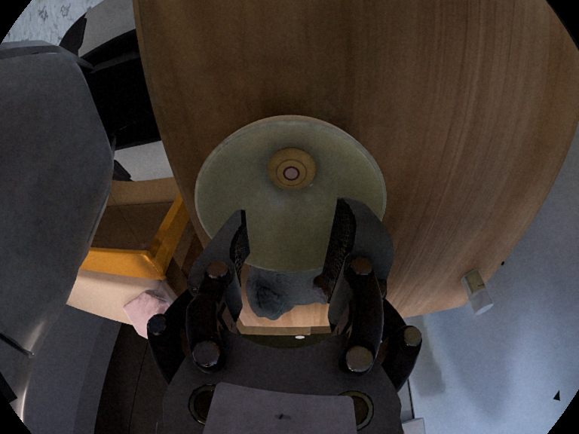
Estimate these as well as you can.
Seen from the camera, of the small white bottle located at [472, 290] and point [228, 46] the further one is the small white bottle located at [472, 290].
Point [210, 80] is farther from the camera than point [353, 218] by 5.0 cm.
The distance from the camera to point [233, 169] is 15.9 cm.
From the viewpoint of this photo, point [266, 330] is 117.7 cm away.
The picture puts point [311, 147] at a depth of 16.7 cm.
